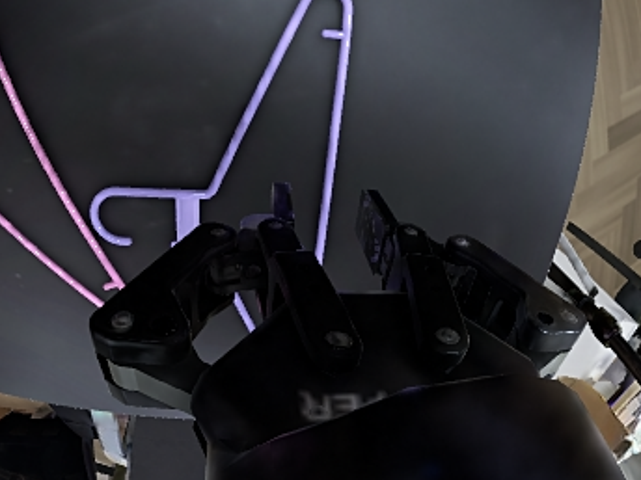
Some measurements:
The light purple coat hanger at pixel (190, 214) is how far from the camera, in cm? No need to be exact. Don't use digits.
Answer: thirty centimetres
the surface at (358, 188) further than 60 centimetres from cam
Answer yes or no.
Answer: no
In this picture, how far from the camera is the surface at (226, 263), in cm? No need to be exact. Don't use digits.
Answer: twelve centimetres
